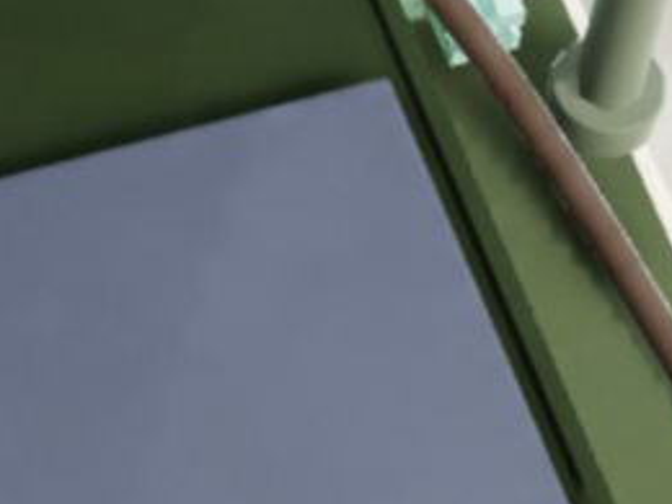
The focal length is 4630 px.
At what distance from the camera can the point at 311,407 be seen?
2065mm

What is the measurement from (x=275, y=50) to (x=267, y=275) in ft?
0.444

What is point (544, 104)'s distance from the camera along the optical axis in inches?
93.22

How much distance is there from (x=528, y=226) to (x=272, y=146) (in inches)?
10.80

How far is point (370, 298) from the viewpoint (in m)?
2.095

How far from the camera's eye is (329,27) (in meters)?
2.191

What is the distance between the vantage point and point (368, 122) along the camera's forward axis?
2.141 m

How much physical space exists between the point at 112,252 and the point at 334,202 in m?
0.106

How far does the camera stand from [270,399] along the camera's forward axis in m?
2.065

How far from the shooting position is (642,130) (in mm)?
2381

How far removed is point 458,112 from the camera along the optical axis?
7.876ft

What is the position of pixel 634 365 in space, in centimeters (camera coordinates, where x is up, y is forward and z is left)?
(-5.7, 233.7, -14.9)

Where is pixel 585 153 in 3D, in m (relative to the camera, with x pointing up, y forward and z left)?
(0.051, 2.395, -0.128)
